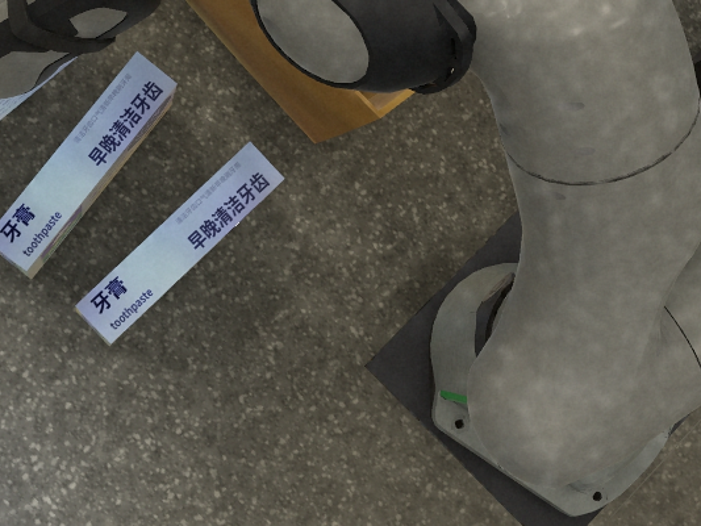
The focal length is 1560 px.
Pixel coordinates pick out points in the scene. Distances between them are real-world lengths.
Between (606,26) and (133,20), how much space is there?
1.077ft

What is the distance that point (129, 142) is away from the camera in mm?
1478

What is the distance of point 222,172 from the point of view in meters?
1.490

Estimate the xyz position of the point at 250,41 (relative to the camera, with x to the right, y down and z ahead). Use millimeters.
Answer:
(-97, -216, 1517)

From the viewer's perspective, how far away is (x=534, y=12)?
77.5 centimetres

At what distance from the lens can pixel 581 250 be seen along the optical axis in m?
0.867

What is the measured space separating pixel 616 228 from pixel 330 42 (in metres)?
0.197

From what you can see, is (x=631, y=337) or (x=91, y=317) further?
(x=91, y=317)

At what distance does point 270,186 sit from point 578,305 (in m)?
0.642

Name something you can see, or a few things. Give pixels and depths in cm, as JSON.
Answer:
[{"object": "box", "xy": [100, 307], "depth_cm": 146.2}]

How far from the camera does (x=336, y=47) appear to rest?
2.502 ft

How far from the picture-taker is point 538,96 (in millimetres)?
795

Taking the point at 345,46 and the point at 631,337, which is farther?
the point at 631,337

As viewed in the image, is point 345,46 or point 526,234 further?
point 526,234

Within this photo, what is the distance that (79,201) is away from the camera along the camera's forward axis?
1.466 meters

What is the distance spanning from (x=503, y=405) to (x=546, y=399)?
2.8 centimetres

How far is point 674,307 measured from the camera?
3.098ft

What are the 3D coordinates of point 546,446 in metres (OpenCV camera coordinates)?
(0.117, 0.110, 0.933)
